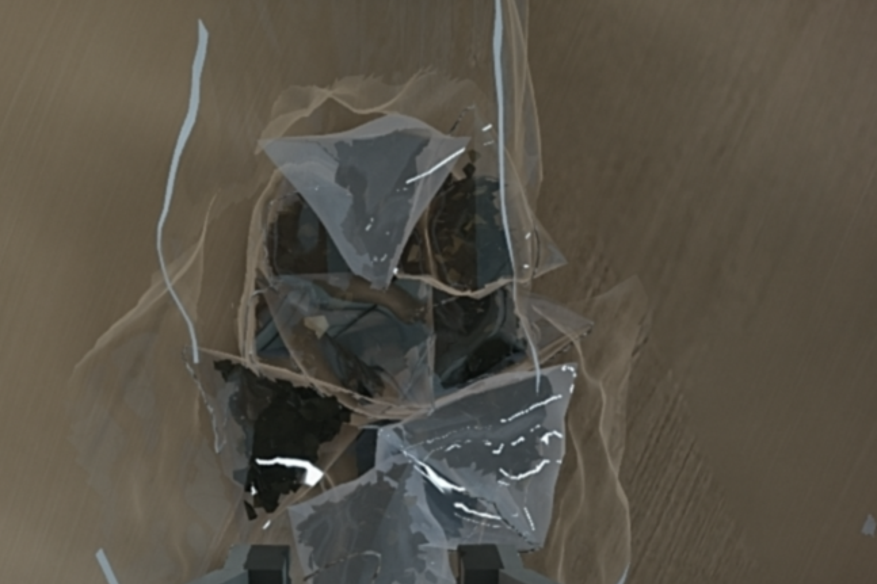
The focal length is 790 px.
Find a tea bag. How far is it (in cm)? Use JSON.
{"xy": [377, 561], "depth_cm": 19.4}
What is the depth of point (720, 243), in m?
0.244
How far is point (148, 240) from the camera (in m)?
0.245
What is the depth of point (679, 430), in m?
0.248
